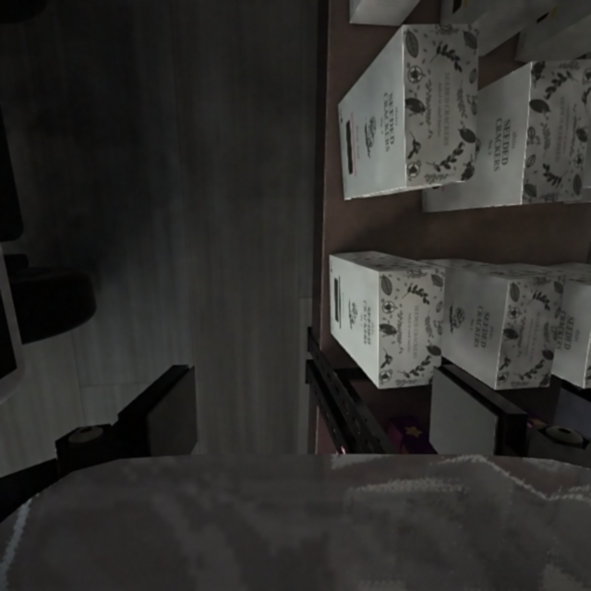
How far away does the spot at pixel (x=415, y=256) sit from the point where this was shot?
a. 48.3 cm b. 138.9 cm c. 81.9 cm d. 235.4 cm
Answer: a.
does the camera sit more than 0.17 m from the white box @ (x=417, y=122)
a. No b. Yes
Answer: b.
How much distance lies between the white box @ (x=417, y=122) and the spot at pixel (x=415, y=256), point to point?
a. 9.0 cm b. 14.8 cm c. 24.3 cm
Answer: c.
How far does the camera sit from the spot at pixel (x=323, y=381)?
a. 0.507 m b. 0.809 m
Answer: a.
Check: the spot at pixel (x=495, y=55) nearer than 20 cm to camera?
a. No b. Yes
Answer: a.
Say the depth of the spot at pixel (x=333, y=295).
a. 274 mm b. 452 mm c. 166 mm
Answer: b.
